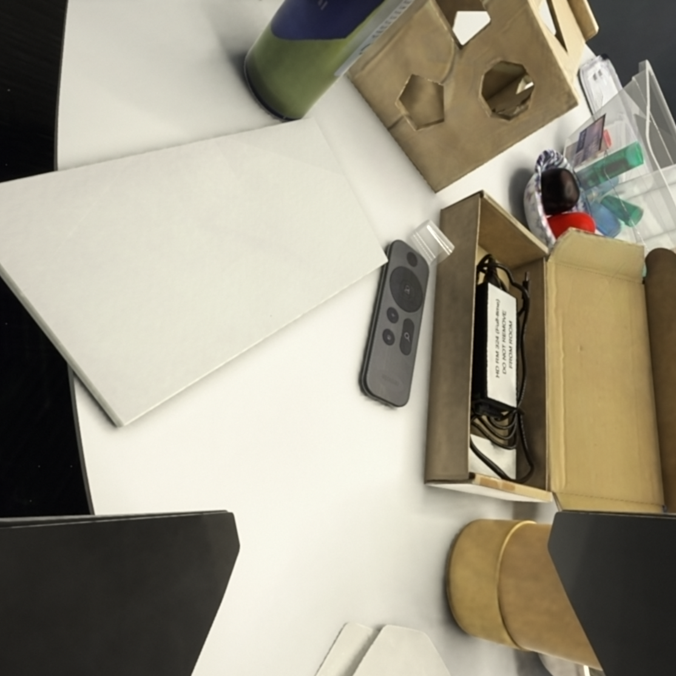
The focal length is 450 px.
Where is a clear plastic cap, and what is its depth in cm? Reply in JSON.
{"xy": [423, 235], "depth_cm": 38.4}
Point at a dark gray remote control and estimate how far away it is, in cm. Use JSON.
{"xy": [405, 283], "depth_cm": 37.2}
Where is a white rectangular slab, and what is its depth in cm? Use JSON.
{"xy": [206, 273], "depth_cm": 25.4}
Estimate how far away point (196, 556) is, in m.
0.082
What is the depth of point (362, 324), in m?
0.343
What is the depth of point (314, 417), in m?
0.300
